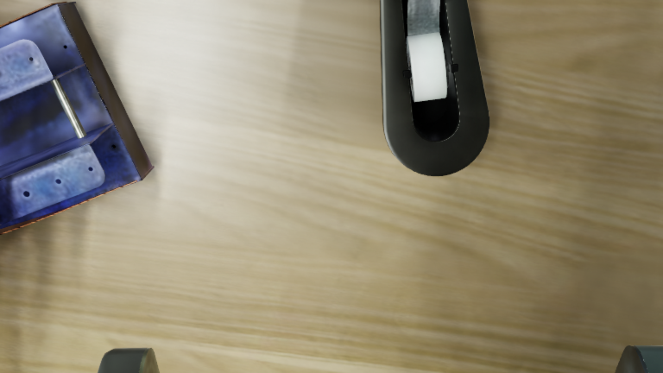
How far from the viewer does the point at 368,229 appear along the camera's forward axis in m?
0.522

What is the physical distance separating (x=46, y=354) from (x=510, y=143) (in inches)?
15.01

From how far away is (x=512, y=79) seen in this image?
48.8 cm

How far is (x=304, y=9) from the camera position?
0.476 m

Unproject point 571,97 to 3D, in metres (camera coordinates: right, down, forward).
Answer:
(0.162, -0.060, 0.491)

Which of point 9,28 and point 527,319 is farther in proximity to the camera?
point 527,319

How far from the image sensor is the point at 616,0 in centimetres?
47.1

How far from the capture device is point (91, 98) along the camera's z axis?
463 millimetres

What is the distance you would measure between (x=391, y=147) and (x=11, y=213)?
9.11 inches

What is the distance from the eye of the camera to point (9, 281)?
539mm

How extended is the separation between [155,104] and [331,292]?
0.185m

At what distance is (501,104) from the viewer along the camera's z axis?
0.493 m

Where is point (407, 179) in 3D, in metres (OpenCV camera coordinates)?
(0.053, -0.005, 0.510)

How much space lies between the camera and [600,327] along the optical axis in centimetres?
54.3

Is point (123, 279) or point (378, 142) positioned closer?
point (378, 142)

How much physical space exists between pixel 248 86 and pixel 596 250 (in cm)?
27.5

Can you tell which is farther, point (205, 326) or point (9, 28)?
point (205, 326)
